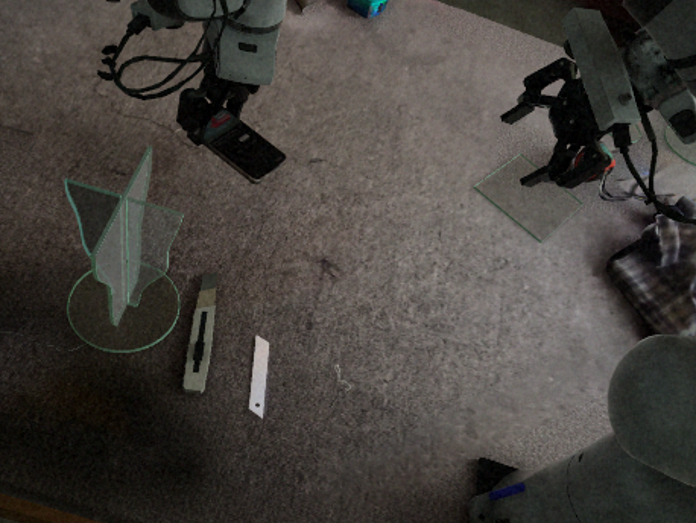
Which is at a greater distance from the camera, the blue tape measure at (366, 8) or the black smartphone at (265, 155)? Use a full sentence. Of the blue tape measure at (366, 8) and the black smartphone at (265, 155), the one sitting further away is the blue tape measure.
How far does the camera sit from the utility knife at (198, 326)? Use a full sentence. The utility knife at (198, 326) is at a depth of 73.0 cm.
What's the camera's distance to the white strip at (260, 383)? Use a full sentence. The camera depth at the white strip at (260, 383) is 71.9 cm.
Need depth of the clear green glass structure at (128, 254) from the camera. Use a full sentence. The camera sees the clear green glass structure at (128, 254) at a depth of 64.4 cm.
